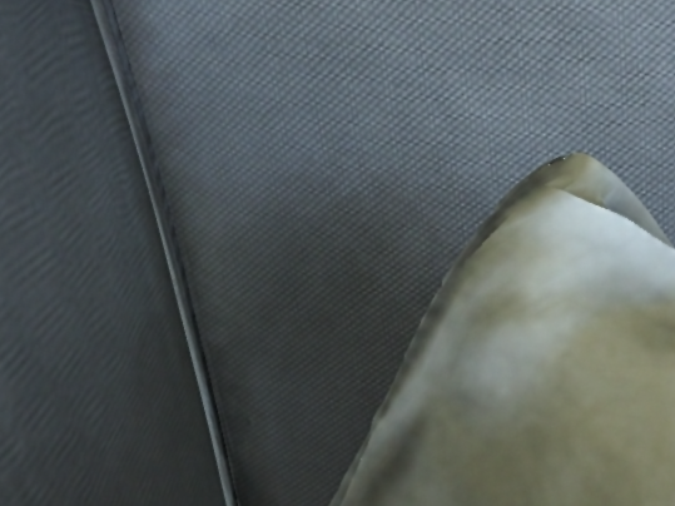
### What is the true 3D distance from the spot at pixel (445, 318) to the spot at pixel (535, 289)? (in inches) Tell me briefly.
Around 0.5 inches, point to point.

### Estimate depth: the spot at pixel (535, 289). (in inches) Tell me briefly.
Maybe 4.8 inches.

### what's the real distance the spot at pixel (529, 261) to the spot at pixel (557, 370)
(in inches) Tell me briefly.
Best guess: 0.6 inches.

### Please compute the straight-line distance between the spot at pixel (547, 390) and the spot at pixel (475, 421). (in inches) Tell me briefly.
It comes to 0.4 inches.

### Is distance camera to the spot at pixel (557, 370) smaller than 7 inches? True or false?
True

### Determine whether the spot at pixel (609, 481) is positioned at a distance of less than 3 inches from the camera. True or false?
False

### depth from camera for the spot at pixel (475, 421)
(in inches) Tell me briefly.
About 4.8 inches from the camera.

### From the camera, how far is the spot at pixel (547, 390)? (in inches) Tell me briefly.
Somewhere near 4.7 inches.

